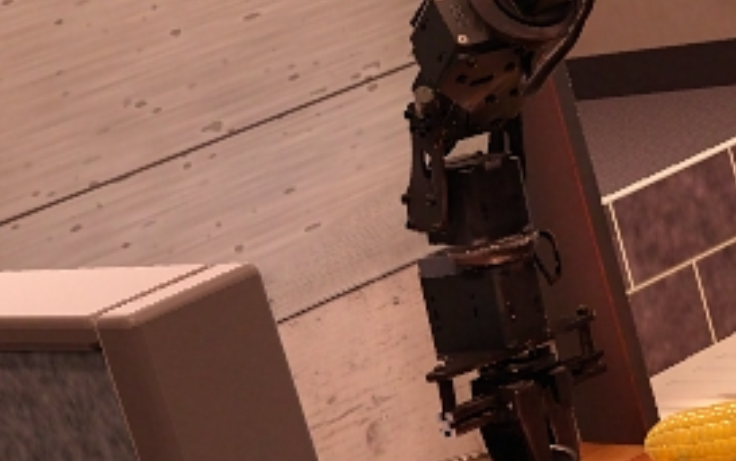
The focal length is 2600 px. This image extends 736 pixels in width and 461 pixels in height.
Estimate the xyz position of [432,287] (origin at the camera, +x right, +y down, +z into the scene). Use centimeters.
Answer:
(2.8, 2.5, 113.2)

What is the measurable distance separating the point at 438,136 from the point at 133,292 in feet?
1.411

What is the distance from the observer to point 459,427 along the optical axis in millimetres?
1093

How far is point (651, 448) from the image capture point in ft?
3.838

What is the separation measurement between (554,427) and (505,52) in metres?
0.174

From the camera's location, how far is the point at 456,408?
3.593 feet

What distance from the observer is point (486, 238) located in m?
1.105

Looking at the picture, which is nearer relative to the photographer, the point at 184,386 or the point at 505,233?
the point at 184,386

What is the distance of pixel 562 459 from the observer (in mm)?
1115

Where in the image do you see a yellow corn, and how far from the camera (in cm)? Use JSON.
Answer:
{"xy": [696, 443], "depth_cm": 115.4}

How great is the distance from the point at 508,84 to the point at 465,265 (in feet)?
0.273

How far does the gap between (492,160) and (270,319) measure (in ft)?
1.458

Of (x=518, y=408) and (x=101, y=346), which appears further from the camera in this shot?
(x=518, y=408)

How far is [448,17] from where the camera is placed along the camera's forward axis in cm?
104.0

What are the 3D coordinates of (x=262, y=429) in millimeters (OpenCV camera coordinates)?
(-27, 51, 668)

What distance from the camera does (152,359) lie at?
0.647m

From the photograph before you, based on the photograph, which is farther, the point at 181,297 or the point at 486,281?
the point at 486,281

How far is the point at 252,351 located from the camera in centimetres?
66.6
